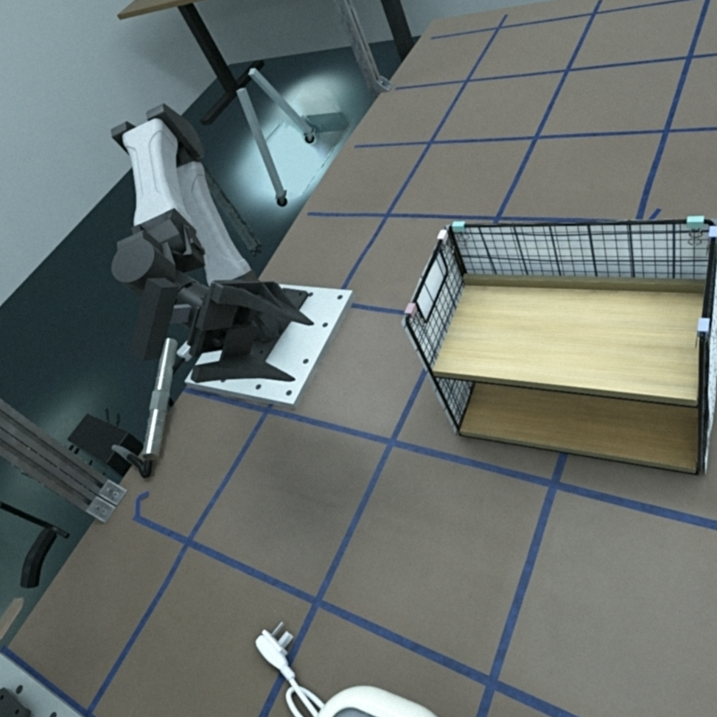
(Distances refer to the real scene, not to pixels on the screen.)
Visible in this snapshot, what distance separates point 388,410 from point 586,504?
315 mm

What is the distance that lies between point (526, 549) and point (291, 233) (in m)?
0.85

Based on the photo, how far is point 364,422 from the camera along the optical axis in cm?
96.6

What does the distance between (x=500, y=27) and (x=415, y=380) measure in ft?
3.64

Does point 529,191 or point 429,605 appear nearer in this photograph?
point 429,605

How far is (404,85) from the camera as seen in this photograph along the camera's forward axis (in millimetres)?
1582

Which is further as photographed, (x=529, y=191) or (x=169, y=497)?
(x=529, y=191)

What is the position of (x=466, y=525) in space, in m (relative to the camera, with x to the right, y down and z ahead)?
(0.137, 0.210, 0.806)

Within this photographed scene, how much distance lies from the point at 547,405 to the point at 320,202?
75.8 centimetres

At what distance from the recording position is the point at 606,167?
1115 mm

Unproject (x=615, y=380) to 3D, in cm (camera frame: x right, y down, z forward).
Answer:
(27.6, 2.3, 67.8)

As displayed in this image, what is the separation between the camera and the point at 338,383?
40.72 inches

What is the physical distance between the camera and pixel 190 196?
38.78 inches

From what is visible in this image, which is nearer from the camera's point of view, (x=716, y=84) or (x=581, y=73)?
(x=716, y=84)

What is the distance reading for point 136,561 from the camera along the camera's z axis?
3.165ft

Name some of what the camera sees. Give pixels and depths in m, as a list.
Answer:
- wire rack (564, 380): 0.701 m
- white power plug (268, 649): 0.782 m

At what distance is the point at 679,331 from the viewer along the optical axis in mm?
686

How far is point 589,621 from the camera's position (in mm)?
690
